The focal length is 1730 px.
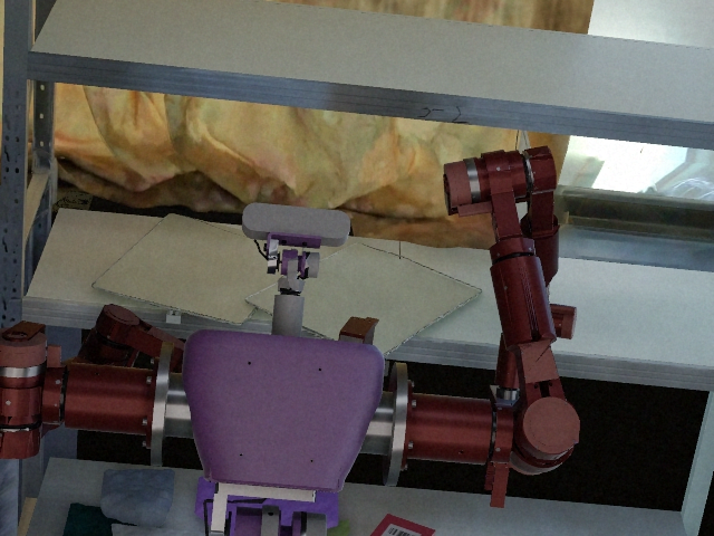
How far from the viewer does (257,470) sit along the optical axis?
2.37 m

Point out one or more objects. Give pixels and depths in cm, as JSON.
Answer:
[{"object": "beige divider panel", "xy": [169, 258], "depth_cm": 332.5}, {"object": "blue-grey crumpled parcel", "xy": [147, 488], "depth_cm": 357.6}]

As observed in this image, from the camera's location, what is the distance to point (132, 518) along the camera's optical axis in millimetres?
3524

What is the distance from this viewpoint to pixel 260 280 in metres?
3.29

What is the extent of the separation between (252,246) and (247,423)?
1082 mm

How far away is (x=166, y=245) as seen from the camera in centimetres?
337.8

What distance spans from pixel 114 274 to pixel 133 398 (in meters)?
0.86

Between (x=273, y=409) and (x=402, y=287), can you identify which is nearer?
(x=273, y=409)

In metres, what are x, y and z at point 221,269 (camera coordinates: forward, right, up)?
(3.309, -0.259, -0.003)

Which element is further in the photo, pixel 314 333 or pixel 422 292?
pixel 422 292

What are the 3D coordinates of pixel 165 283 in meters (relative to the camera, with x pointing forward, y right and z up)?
(3.228, -0.357, -0.028)

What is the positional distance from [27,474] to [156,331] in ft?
3.76

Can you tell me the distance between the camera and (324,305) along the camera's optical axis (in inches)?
126.62

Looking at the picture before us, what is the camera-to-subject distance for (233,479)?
2367 millimetres

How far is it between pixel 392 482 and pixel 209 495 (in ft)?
4.25

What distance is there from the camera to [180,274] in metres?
3.27

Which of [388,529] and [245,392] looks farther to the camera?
[388,529]

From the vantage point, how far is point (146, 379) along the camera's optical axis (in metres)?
2.42
